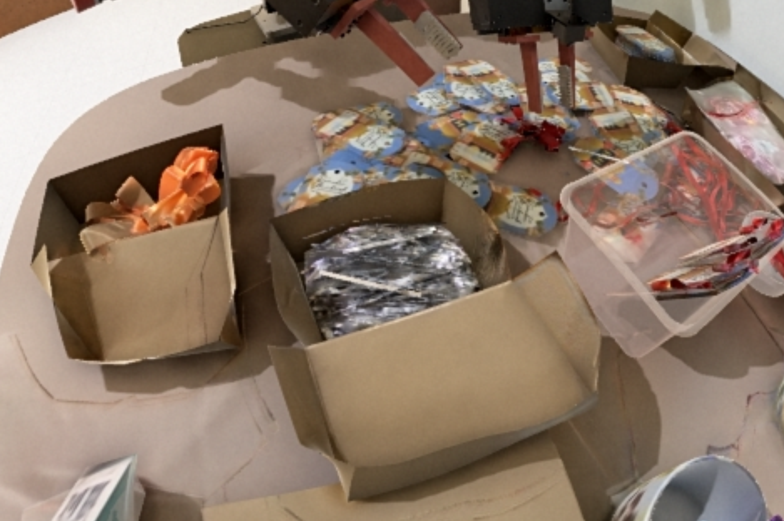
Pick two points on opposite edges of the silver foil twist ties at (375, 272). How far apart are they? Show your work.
Physical span: about 12.9 cm
Opposite edges: (307, 295), (461, 244)
Span in the image = sqrt((461 - 307)^2 + (295 - 244)^2) = 162 px
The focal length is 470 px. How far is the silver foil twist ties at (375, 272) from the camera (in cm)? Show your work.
Distance = focal length * physical span / span in the image = 470 * 12.9 / 162 = 37.4 cm
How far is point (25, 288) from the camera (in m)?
0.39
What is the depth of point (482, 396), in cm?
24.3
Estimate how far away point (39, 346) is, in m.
0.34
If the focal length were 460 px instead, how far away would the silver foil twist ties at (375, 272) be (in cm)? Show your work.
Distance = focal length * physical span / span in the image = 460 * 12.9 / 162 = 36.6 cm
